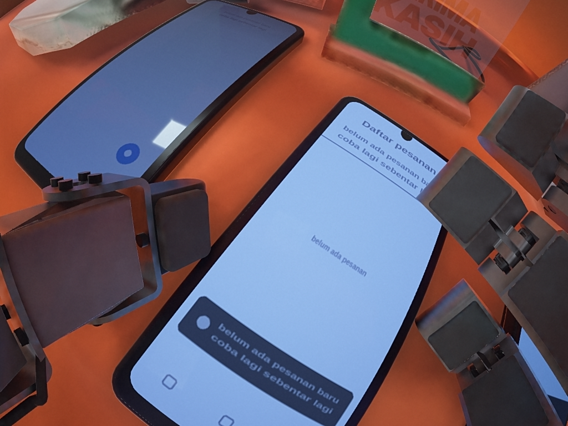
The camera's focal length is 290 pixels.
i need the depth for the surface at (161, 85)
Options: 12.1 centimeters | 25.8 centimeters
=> 12.1 centimeters
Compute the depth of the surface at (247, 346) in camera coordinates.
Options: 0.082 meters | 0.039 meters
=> 0.082 meters
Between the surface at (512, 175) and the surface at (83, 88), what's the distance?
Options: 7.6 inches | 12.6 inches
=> 7.6 inches
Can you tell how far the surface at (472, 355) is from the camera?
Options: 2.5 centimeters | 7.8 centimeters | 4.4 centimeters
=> 7.8 centimeters
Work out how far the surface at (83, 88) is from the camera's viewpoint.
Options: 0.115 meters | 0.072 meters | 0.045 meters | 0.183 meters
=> 0.115 meters
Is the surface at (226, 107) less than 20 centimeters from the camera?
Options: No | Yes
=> Yes
